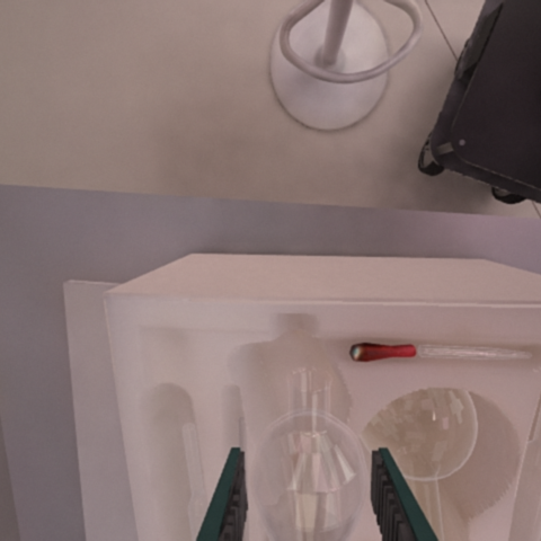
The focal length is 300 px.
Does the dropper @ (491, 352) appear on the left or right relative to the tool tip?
right

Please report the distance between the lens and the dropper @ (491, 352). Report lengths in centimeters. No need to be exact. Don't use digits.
eighteen centimetres

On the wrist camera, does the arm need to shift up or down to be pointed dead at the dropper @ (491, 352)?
up

